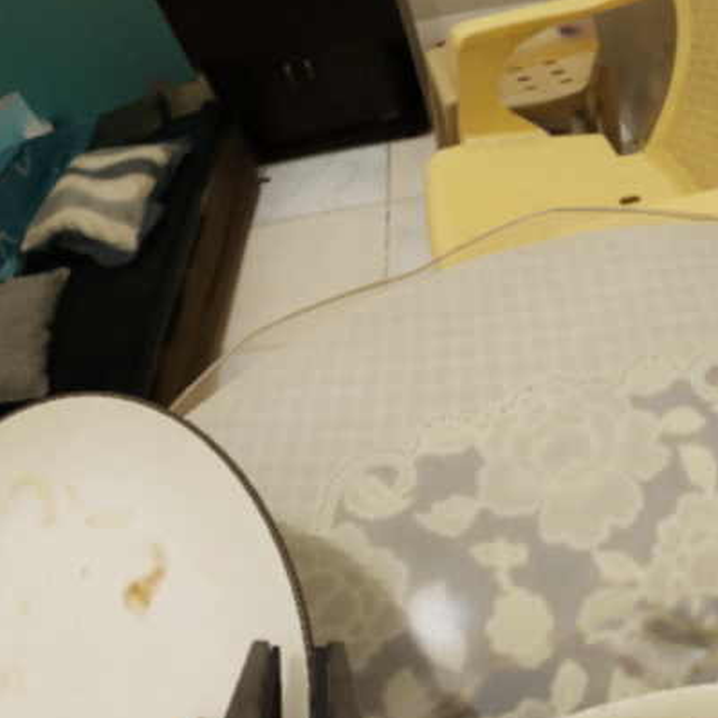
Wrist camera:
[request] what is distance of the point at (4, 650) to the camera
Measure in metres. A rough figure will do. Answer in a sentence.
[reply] The camera is separated from the point at (4, 650) by 0.16 m.
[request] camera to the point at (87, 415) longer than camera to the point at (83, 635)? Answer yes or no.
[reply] Yes.
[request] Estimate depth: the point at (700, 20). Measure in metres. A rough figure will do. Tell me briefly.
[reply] The point at (700, 20) is at a depth of 0.56 m.
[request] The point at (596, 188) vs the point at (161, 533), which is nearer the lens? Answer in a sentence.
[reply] Of the point at (596, 188) and the point at (161, 533), the shallower in depth is the point at (161, 533).
